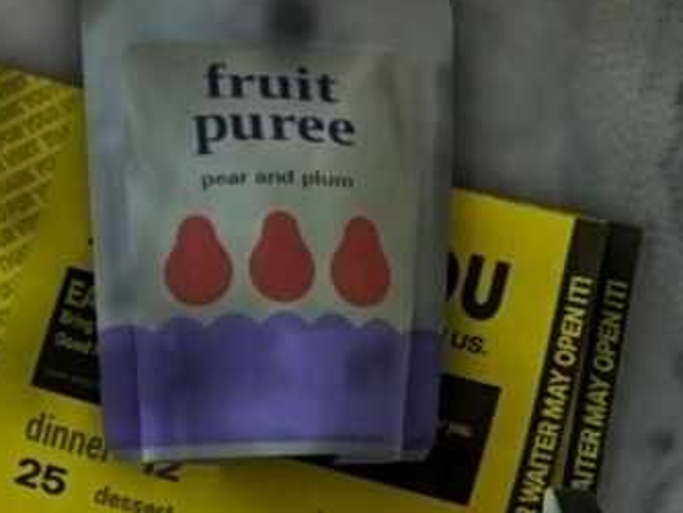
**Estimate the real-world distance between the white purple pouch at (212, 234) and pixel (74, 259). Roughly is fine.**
4cm

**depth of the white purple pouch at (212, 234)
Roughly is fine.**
22cm

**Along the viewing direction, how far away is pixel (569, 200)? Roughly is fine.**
25cm

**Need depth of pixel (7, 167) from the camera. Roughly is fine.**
24cm

